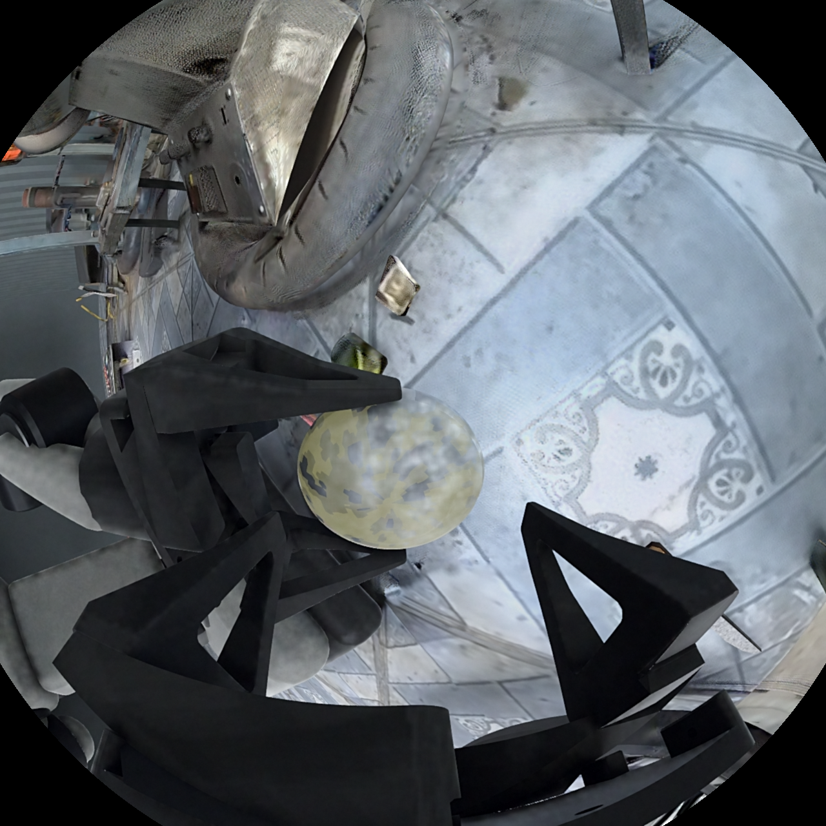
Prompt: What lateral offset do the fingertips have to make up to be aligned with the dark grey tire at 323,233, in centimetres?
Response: Left 5.6 cm.

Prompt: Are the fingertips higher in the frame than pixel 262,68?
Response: No.

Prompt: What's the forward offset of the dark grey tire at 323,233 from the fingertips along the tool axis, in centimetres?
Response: 18.4 cm.

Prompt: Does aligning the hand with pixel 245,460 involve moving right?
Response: No.

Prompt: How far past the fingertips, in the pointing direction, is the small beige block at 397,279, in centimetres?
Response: 19.2 cm.

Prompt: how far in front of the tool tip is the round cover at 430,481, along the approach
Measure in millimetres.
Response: 9 mm.

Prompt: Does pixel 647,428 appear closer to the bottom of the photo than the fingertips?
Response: No.

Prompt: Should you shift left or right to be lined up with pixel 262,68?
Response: Left.

